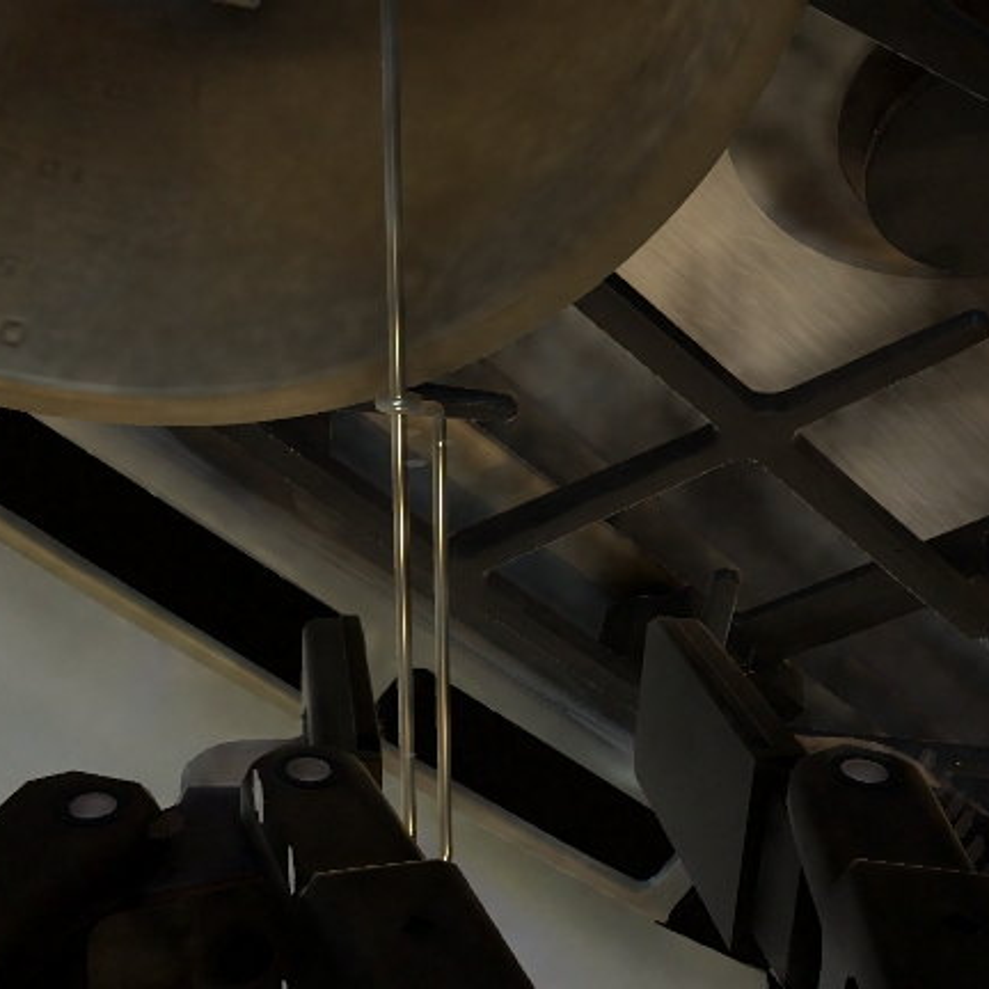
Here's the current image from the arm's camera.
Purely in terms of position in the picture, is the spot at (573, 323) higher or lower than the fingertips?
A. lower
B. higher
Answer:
B
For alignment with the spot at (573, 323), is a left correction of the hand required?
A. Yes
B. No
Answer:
B
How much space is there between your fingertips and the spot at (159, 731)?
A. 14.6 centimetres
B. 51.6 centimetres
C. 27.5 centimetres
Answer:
C
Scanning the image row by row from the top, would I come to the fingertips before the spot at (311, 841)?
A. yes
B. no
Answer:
A
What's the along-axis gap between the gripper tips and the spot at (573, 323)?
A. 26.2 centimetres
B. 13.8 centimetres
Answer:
A
